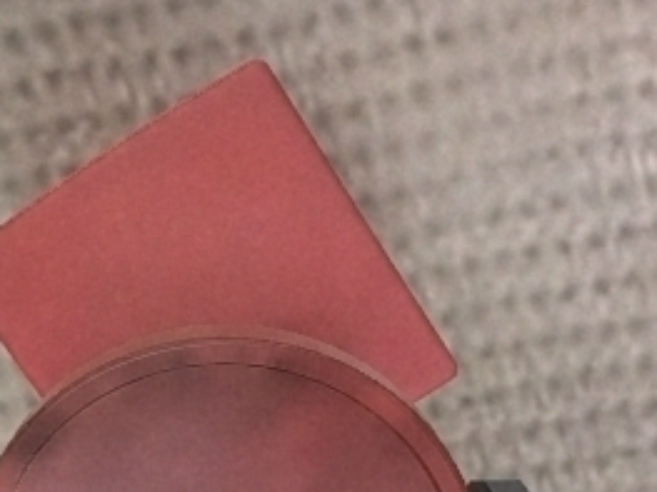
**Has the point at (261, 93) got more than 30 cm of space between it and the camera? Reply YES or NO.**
NO.

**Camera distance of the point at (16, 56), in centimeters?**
Its depth is about 25.2 cm.

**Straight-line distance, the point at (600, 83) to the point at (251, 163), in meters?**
Best guess: 0.115 m.

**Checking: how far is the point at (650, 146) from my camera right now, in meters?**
0.272 m, roughly.

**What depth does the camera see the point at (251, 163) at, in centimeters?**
About 19.0 cm from the camera.

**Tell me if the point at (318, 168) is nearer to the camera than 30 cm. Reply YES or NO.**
YES.

